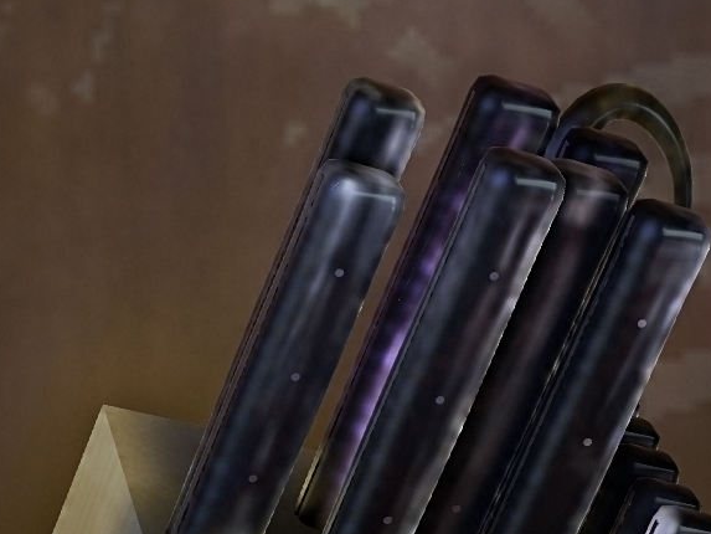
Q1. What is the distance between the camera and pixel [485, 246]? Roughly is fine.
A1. 68 centimetres

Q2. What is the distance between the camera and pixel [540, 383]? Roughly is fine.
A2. 72 centimetres

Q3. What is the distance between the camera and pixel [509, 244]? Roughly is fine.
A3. 68 centimetres

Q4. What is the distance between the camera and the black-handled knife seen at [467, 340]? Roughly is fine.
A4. 69 centimetres

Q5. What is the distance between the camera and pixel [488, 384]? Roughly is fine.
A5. 71 centimetres

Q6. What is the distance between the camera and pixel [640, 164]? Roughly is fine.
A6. 73 centimetres

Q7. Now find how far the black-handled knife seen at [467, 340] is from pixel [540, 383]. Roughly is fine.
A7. 3 centimetres

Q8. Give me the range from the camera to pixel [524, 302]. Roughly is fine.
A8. 70 centimetres

